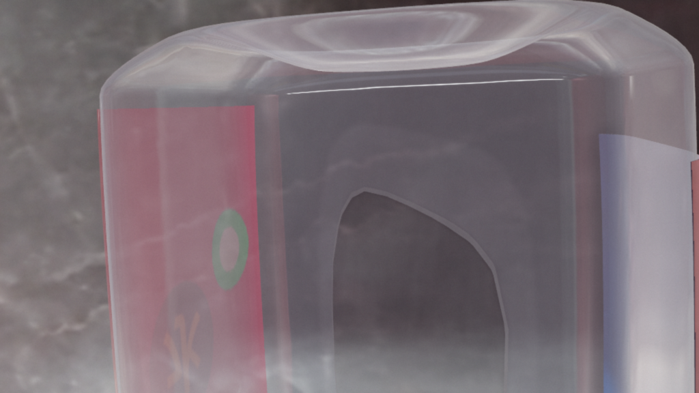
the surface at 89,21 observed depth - 127 mm
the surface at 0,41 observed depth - 131 mm
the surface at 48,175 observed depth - 133 mm
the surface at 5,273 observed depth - 138 mm
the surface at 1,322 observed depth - 140 mm
